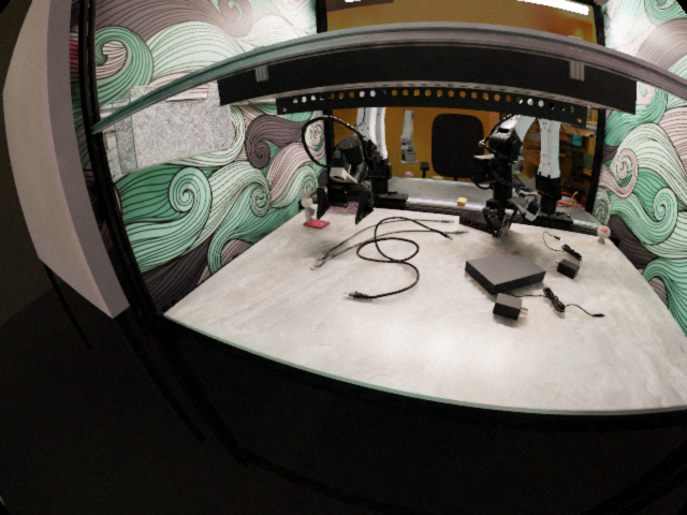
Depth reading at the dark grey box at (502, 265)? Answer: 21.7 inches, roughly.
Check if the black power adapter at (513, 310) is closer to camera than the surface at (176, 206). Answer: Yes
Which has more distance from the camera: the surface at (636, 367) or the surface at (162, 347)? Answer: The surface at (162, 347) is further.
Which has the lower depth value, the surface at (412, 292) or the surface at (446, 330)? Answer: I'd say the surface at (446, 330).
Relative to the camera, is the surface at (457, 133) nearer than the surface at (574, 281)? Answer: No
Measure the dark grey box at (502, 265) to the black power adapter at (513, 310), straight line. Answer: I get 5.8 inches.
